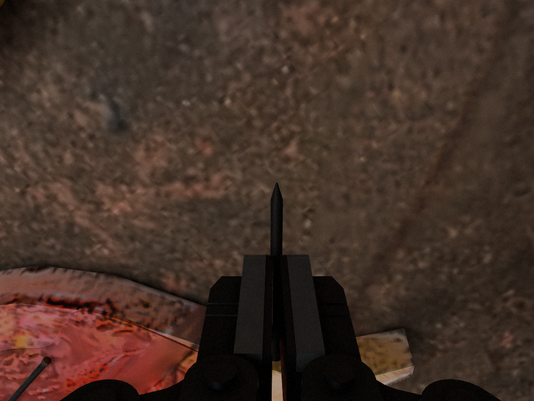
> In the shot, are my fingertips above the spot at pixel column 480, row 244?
No.
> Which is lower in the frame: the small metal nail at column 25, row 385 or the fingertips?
The small metal nail at column 25, row 385.
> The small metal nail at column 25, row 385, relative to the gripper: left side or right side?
Left.
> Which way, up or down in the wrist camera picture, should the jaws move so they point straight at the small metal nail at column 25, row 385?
Down.
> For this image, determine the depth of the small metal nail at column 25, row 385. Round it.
24 centimeters.
